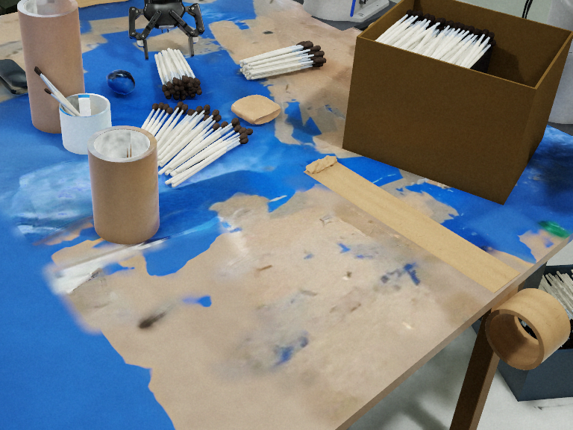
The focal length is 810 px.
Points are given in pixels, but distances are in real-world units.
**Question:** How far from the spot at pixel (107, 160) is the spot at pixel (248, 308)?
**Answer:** ~28.0 centimeters.

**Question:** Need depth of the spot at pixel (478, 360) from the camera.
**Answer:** ~170.0 centimeters.

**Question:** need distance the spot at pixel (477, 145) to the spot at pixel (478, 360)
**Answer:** ~57.5 centimeters.

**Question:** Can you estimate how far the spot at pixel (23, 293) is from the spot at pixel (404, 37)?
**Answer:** ~73.1 centimeters.

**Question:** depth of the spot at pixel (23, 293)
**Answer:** ~110.0 centimeters.

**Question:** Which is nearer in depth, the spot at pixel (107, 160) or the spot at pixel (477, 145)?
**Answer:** The spot at pixel (107, 160).

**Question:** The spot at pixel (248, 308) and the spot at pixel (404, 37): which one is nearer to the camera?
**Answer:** The spot at pixel (248, 308).

